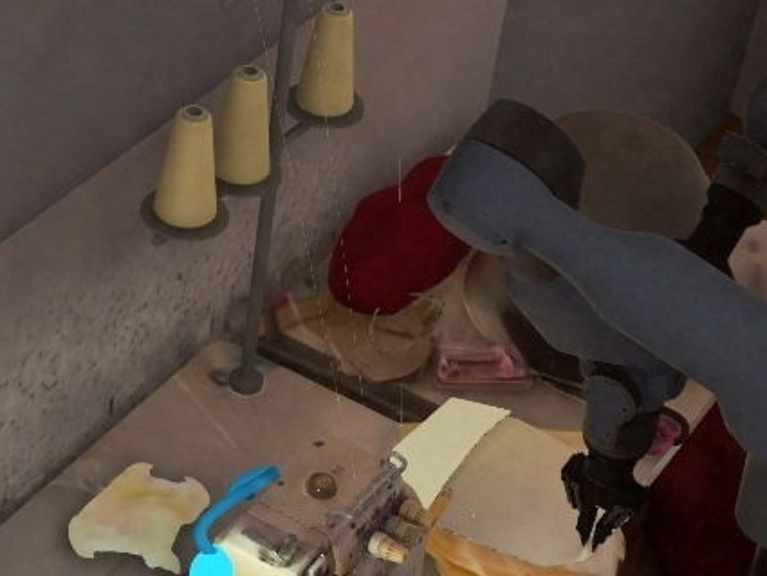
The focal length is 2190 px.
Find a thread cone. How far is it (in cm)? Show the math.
Pixel: (192, 134)
Edges: (184, 106), (184, 227)
Apparent span = 227 - 106 = 121 px
Actual span ≈ 12.3 cm
Distance from the camera = focal length * actual span / apparent span = 2190 * 12.3 / 121 = 222.6 cm
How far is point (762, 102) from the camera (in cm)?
239.1
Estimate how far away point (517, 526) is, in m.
2.380
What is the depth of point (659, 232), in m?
2.548
